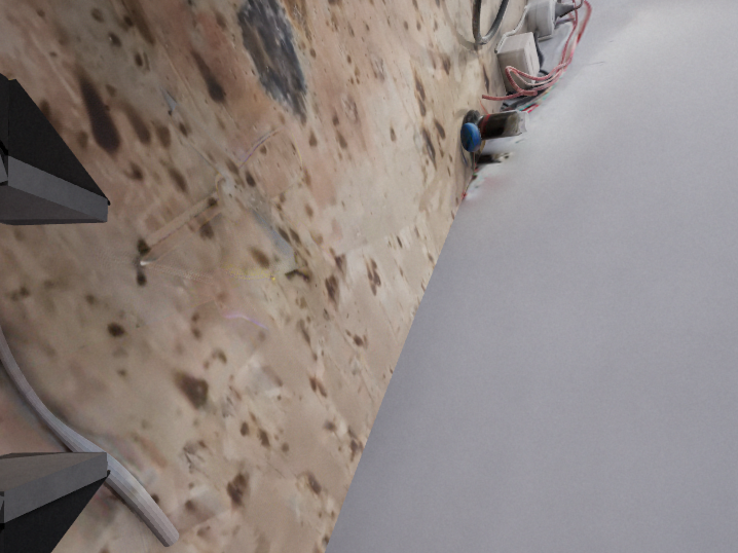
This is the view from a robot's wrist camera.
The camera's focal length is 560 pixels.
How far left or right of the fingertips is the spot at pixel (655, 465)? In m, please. My estimate is 0.251 m to the right.
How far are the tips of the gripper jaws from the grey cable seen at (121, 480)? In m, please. 0.123 m from the fingertips.
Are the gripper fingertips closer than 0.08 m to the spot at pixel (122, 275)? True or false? false
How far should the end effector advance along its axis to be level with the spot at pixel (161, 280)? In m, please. 0.123 m more.
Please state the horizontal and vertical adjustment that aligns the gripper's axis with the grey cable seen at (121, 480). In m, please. The gripper should go 0.037 m to the left and 0.064 m down.
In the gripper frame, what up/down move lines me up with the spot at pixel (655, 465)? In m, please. In the gripper's own frame, the vertical correction needed to align with the spot at pixel (655, 465) is 0.086 m down.
